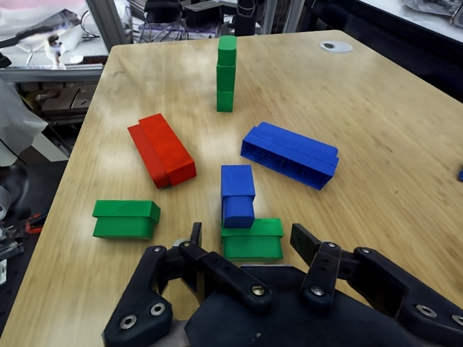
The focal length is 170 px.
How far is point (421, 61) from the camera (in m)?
0.484
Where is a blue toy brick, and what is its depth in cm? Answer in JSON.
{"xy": [234, 187], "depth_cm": 15.8}
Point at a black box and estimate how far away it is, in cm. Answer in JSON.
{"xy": [199, 23], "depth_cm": 54.9}
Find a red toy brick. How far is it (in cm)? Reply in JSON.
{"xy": [174, 158], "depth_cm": 22.1}
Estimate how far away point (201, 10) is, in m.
0.531
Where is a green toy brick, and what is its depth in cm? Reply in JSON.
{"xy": [258, 238], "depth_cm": 16.6}
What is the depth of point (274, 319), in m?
0.064
